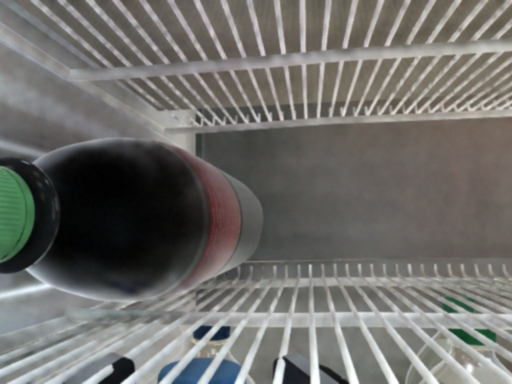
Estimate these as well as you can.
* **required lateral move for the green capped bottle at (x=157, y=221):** Left
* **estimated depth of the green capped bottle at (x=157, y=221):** 0.175 metres
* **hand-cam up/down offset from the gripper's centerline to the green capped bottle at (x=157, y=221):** 0.042 metres up
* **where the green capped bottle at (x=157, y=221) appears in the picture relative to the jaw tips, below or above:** Above
